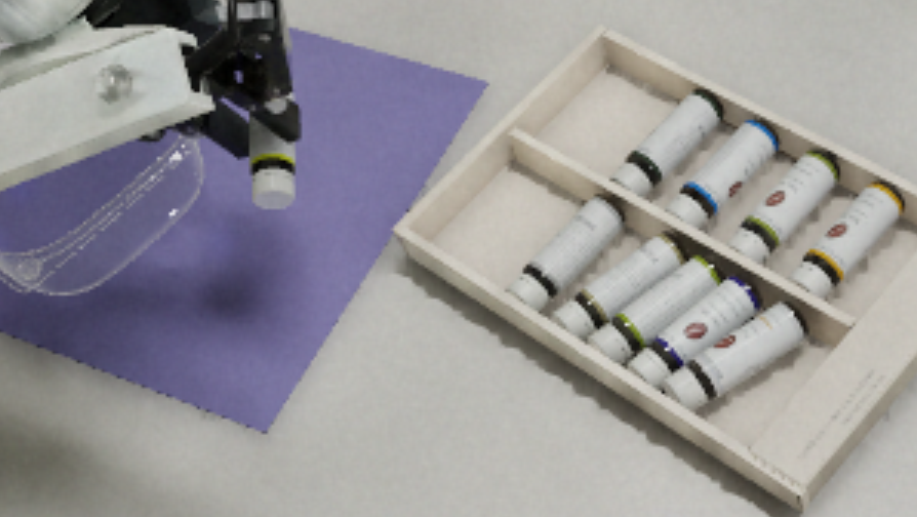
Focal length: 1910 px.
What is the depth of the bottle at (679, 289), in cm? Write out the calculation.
Physical size ≈ 6.2 cm
Endpoints: (624, 336), (713, 261)
Size in the image = √((713 − 624)² + (336 − 261)²) = 116 px
Distance = focal length × physical size ÷ size in the image = 1910 × 6.2 ÷ 116 = 102.1 cm
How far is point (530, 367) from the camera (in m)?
1.015
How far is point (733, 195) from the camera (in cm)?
104.6
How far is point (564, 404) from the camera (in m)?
0.997
